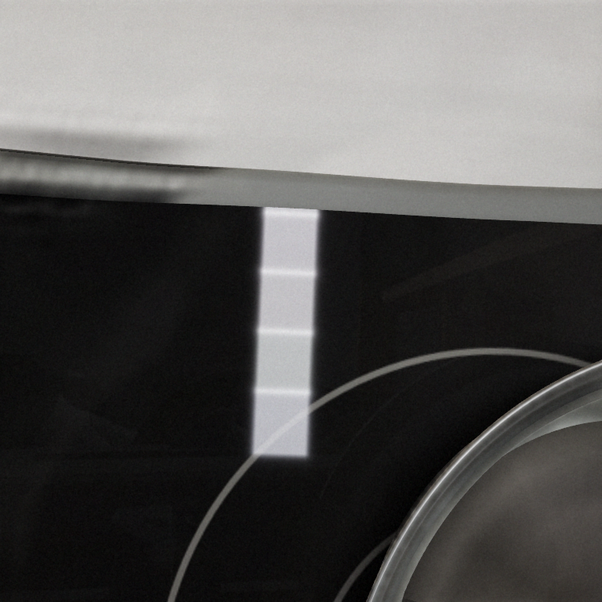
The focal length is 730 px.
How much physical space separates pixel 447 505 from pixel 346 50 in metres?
0.08

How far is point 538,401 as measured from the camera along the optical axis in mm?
86

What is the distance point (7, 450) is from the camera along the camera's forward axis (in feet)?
0.36

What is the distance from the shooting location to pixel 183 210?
11.4cm

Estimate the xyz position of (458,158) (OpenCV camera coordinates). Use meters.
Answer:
(0.026, -0.024, 0.122)

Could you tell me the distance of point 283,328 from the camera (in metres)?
0.11

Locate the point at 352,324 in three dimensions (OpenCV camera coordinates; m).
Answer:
(0.008, 0.004, 0.115)

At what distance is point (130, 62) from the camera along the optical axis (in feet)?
0.39

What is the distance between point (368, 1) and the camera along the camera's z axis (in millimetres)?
123

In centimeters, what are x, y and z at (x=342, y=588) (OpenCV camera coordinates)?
(0.6, 4.4, 11.2)

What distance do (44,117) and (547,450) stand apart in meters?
0.10

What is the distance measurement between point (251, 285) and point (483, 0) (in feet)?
0.21

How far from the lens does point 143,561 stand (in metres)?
0.11

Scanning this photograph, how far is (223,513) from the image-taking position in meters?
0.11

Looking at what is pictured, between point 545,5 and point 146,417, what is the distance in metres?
0.10

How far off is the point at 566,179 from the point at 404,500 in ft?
0.20

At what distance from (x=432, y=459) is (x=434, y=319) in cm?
2.2

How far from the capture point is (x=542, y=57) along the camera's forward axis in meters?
0.12
